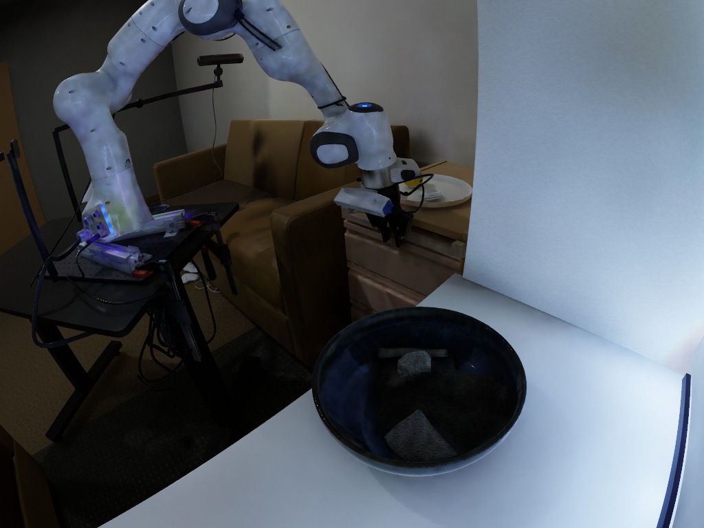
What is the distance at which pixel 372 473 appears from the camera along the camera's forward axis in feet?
0.87

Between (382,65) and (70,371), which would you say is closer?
(70,371)

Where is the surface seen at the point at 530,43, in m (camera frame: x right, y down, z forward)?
(0.202, -0.249, 0.298)

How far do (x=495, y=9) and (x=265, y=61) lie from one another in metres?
0.44

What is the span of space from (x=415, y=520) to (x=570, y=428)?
0.18 m

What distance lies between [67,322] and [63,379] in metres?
1.29

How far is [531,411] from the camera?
301 millimetres

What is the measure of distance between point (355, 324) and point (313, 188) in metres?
1.41

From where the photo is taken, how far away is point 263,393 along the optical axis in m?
1.27

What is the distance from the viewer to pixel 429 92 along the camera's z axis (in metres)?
1.39

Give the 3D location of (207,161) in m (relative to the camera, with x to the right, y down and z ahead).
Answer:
(-1.033, -0.737, 2.252)

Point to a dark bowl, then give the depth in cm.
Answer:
(339, 361), 33.6 cm

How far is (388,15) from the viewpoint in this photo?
132.3 cm

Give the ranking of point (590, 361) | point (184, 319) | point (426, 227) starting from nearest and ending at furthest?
point (590, 361), point (184, 319), point (426, 227)

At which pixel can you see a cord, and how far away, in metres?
(146, 298), 0.574 metres

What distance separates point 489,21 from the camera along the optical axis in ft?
1.04

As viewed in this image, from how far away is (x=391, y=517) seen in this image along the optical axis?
227 millimetres

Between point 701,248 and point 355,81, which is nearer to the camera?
point 701,248

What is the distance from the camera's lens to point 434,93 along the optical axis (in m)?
1.37
